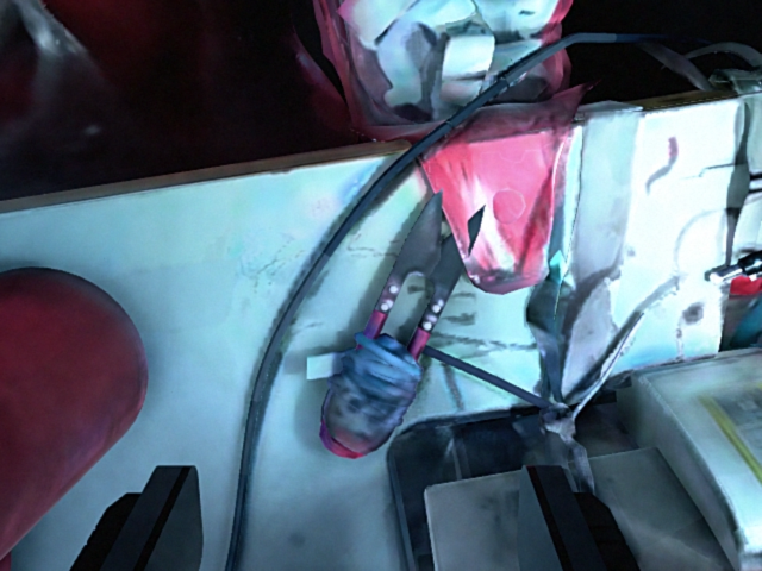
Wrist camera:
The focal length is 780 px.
Where does the dark cable sit laterally compared with the fingertips (centimetres)? Round it. Answer: Left 3 centimeters
Where does the spot at pixel (649,515) sit laterally compared with the fingertips (centimetres)? Round it. Answer: Right 10 centimeters
Where does the spot at pixel (254,546) sit laterally compared with the fingertips (centimetres)? Round it. Answer: Left 5 centimeters
Where does the spot at pixel (114,81) sit laterally compared with the fingertips (centimetres)? Round it. Answer: Left 15 centimeters
